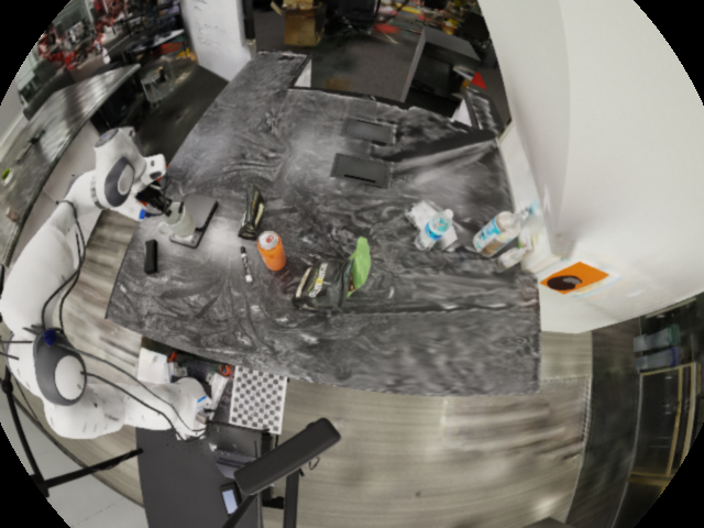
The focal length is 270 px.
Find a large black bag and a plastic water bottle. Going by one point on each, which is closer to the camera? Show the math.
Large black bag: pixel (331, 276), depth: about 67.4 cm
Plastic water bottle: pixel (428, 233), depth: about 80.6 cm
Comparison: 67.4 < 80.6
Answer: large black bag
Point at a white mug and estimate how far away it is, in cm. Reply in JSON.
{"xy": [182, 230], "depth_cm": 70.1}
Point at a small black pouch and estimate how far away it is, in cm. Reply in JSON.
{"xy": [245, 229], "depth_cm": 78.3}
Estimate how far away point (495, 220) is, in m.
0.80
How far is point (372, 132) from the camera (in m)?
1.09
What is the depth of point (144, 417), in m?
0.41
